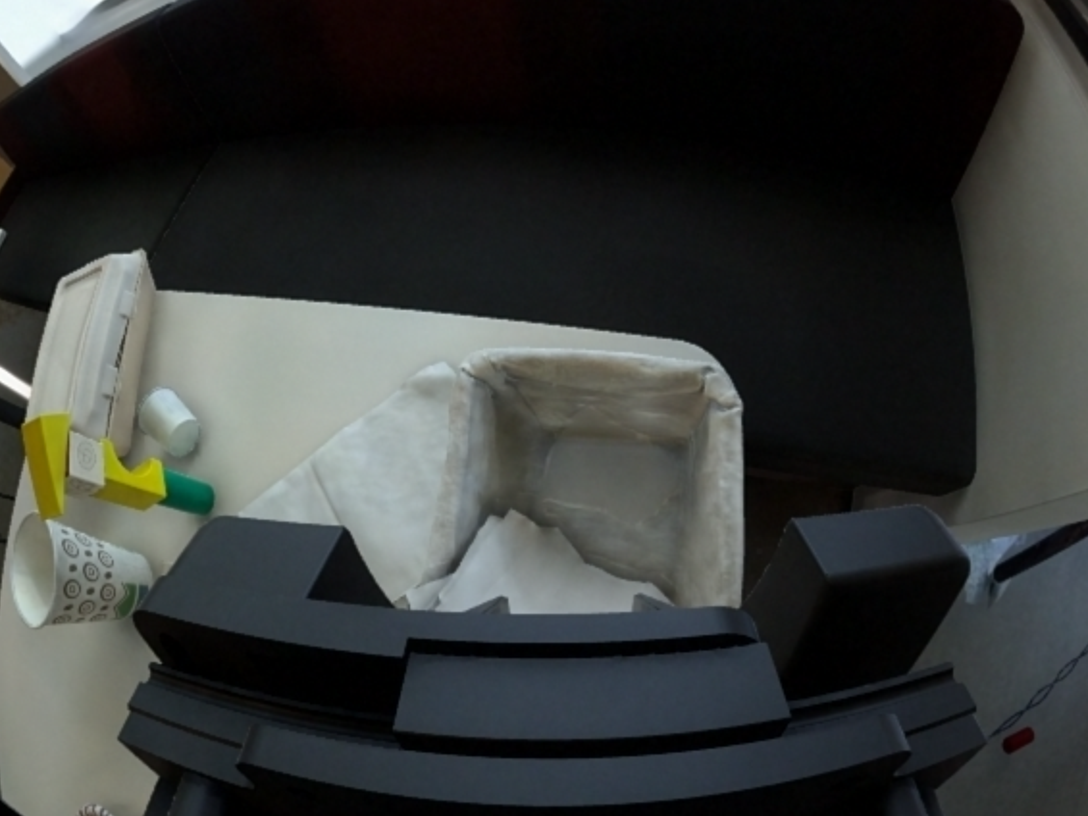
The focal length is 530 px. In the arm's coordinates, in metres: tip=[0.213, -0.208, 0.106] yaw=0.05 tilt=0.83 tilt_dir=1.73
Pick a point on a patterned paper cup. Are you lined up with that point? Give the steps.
Patterned paper cup: pixel (58, 559)
Spot straight below the gripper: (597, 594)
Offset right in the image ≈ -0.366 m
Offset up in the image ≈ -0.019 m (measured parallel to the ground, though from here the point appears above the landing spot)
Image right, in the arm's axes = (cos(yaw), sin(yaw)) = (cos(0.05), sin(0.05)) = (0.999, 0.050)
Image up, in the arm's axes = (-sin(yaw), cos(yaw)) = (-0.050, 0.999)
Move = offset right * image right + offset up * image up = -0.366 * (0.999, 0.050) + (-0.019) * (-0.050, 0.999) = (-0.365, -0.037) m
New position = tip + move = (0.213, -0.208) + (-0.365, -0.037) = (-0.152, -0.245) m
Length of the move = sqrt((-0.365)^2 + (-0.037)^2) = 0.367 m
Lined up (within 0.02 m)? 0.367 >= 0.02, so no
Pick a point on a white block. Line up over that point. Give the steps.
White block: pixel (81, 447)
Spot straight below the gripper: (597, 594)
Offset right in the image ≈ -0.302 m
Offset up in the image ≈ 0.056 m
Image right, in the arm's axes = (cos(yaw), sin(yaw)) = (cos(0.05), sin(0.05)) = (0.999, 0.050)
Image up, in the arm's axes = (-sin(yaw), cos(yaw)) = (-0.050, 0.999)
Move = offset right * image right + offset up * image up = -0.302 * (0.999, 0.050) + 0.056 * (-0.050, 0.999) = (-0.304, 0.041) m
New position = tip + move = (0.213, -0.208) + (-0.304, 0.041) = (-0.091, -0.167) m
Length of the move = sqrt((-0.304)^2 + 0.041^2) = 0.307 m
Already lined up (within 0.02 m)? 0.307 >= 0.02, so no
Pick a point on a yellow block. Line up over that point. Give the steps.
Yellow block: pixel (47, 468)
Spot straight below the gripper: (597, 594)
Offset right in the image ≈ -0.304 m
Offset up in the image ≈ 0.036 m
Image right, in the arm's axes = (cos(yaw), sin(yaw)) = (cos(0.05), sin(0.05)) = (0.999, 0.050)
Image up, in the arm's axes = (-sin(yaw), cos(yaw)) = (-0.050, 0.999)
Move = offset right * image right + offset up * image up = -0.304 * (0.999, 0.050) + 0.036 * (-0.050, 0.999) = (-0.305, 0.021) m
New position = tip + move = (0.213, -0.208) + (-0.305, 0.021) = (-0.092, -0.187) m
Length of the move = sqrt((-0.305)^2 + 0.021^2) = 0.306 m
Already lined up (within 0.02 m)? 0.306 >= 0.02, so no
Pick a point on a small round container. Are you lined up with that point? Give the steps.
Small round container: pixel (153, 412)
Spot straight below the gripper: (597, 594)
Offset right in the image ≈ -0.357 m
Offset up in the image ≈ 0.112 m
Image right, in the arm's axes = (cos(yaw), sin(yaw)) = (cos(0.05), sin(0.05)) = (0.999, 0.050)
Image up, in the arm's axes = (-sin(yaw), cos(yaw)) = (-0.050, 0.999)
Move = offset right * image right + offset up * image up = -0.357 * (0.999, 0.050) + 0.112 * (-0.050, 0.999) = (-0.362, 0.094) m
New position = tip + move = (0.213, -0.208) + (-0.362, 0.094) = (-0.149, -0.114) m
Length of the move = sqrt((-0.362)^2 + 0.094^2) = 0.374 m
Lined up (within 0.02 m)? 0.374 >= 0.02, so no
